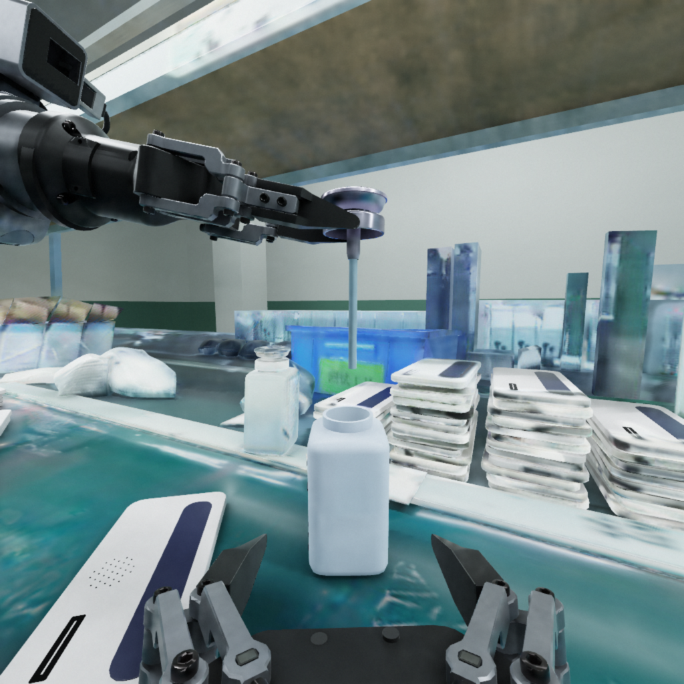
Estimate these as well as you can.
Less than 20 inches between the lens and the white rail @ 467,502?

yes

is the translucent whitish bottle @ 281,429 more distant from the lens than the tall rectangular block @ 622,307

no

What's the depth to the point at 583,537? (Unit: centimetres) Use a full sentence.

From where the picture was taken, the point at 583,537 is about 23.4 centimetres away.

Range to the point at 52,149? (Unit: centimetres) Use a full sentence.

The depth of the point at 52,149 is 18.9 centimetres.

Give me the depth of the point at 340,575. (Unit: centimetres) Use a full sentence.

Along the camera's viewing axis, the point at 340,575 is 20.9 centimetres out.

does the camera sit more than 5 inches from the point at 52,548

yes

